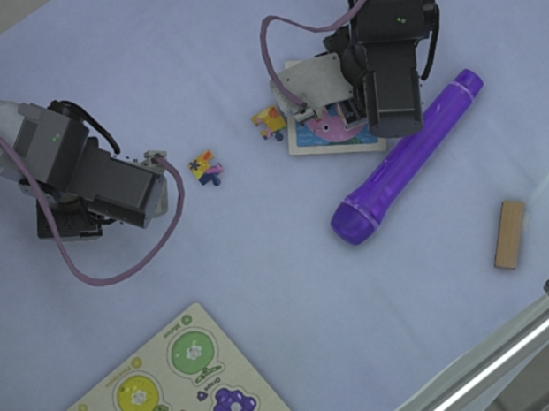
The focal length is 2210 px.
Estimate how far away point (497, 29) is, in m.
2.504
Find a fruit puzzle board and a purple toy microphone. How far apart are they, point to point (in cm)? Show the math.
Fruit puzzle board: pixel (239, 365), depth ~ 241.1 cm
Purple toy microphone: pixel (407, 159), depth ~ 242.7 cm
Gap in the image plane ~ 29.1 cm
Depth gap = 242.7 - 241.1 = 1.6 cm
Total distance = sqrt(gap in the image plane**2 + depth gap**2) = sqrt(29.1**2 + 1.6**2) = 29.1 cm
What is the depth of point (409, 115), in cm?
221.1
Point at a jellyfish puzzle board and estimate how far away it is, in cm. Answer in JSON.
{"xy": [358, 147], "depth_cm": 246.7}
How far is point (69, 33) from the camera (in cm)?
250.3
